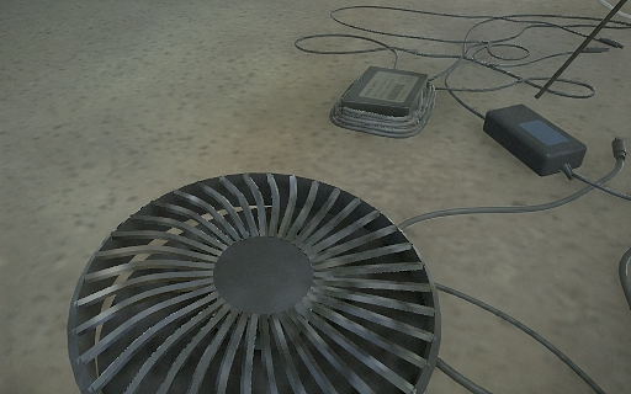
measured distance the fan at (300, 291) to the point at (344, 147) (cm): 30.1
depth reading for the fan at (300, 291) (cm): 25.9
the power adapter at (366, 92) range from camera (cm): 57.6
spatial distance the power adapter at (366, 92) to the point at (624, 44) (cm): 47.2
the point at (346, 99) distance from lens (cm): 56.5
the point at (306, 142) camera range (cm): 54.8
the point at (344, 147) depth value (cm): 53.7
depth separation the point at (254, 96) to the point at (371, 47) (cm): 12.8
